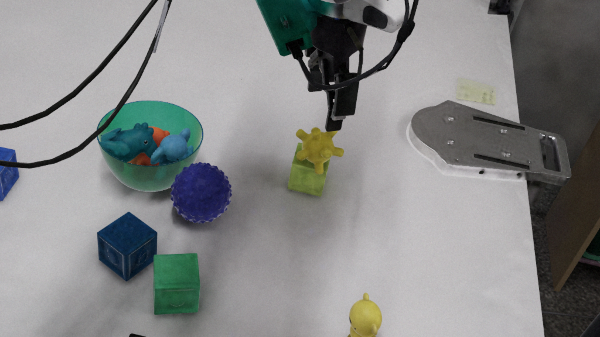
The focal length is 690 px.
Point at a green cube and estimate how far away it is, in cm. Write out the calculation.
Location: (174, 291)
Opposite edges: (175, 253), (177, 313)
Span in pixels = √((177 − 175)² + (313 − 253)²) = 60 px
Actual span ≈ 7.5 cm
Distance from the camera = focal length × actual span / span in pixels = 690 × 7.5 / 60 = 86.2 cm
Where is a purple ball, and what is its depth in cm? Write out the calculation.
Location: (195, 182)
Opposite edges: (189, 220), (213, 165)
Span in pixels = √((213 − 189)² + (220 − 165)²) = 60 px
Actual span ≈ 8.4 cm
Distance from the camera = focal length × actual span / span in pixels = 690 × 8.4 / 60 = 96.6 cm
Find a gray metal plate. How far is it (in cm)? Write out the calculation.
Location: (488, 143)
Opposite edges: (409, 127), (570, 177)
Span in pixels = √((570 − 409)² + (177 − 127)²) = 169 px
Actual span ≈ 28.3 cm
Distance from the camera = focal length × actual span / span in pixels = 690 × 28.3 / 169 = 115.5 cm
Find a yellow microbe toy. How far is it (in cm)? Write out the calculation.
Location: (312, 151)
Opposite edges: (319, 129), (320, 174)
Span in pixels = √((320 − 319)² + (174 − 129)²) = 45 px
Actual span ≈ 7.0 cm
Distance from the camera = focal length × actual span / span in pixels = 690 × 7.0 / 45 = 107.3 cm
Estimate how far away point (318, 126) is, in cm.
119.7
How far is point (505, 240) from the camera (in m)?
1.055
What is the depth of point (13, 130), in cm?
107.6
